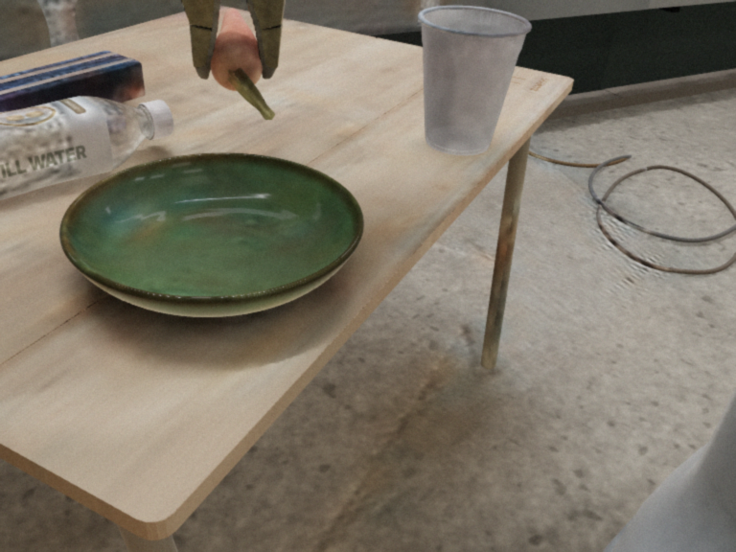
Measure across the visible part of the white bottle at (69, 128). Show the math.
Physical span ≈ 6.6 cm
Opposite edges: (63, 99), (80, 178)
Span in pixels = √((80 − 63)² + (178 − 99)²) = 81 px
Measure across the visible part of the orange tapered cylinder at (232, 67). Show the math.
Physical span ≈ 3.9 cm
Opposite edges: (211, 73), (260, 61)
Span in pixels = √((260 − 211)² + (73 − 61)²) = 50 px
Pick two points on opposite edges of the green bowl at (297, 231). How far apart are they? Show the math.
Physical span ≈ 19.4 cm
Opposite edges: (59, 234), (362, 234)
Span in pixels = 362 − 59 = 303 px
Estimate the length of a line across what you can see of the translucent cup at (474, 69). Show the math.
Physical span ≈ 14.4 cm
Opposite edges: (474, 6), (474, 155)
Span in pixels = 155 − 6 = 149 px
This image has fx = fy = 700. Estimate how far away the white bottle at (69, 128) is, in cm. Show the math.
Distance from the camera = focal length × physical span / span in pixels = 700 × 6.6 / 81 = 57.0 cm
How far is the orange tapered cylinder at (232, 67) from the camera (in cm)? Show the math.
Distance from the camera = focal length × physical span / span in pixels = 700 × 3.9 / 50 = 54.6 cm
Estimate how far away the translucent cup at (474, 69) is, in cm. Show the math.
Distance from the camera = focal length × physical span / span in pixels = 700 × 14.4 / 149 = 67.7 cm
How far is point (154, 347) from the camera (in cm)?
41.9
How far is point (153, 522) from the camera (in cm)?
31.8
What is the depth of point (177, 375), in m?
0.40
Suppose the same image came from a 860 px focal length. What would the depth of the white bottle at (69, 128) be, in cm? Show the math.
Distance from the camera = focal length × physical span / span in pixels = 860 × 6.6 / 81 = 70.1 cm
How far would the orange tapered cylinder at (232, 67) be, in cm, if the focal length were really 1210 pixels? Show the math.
Distance from the camera = focal length × physical span / span in pixels = 1210 × 3.9 / 50 = 94.4 cm
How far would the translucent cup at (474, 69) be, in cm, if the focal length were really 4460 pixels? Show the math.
Distance from the camera = focal length × physical span / span in pixels = 4460 × 14.4 / 149 = 431.0 cm
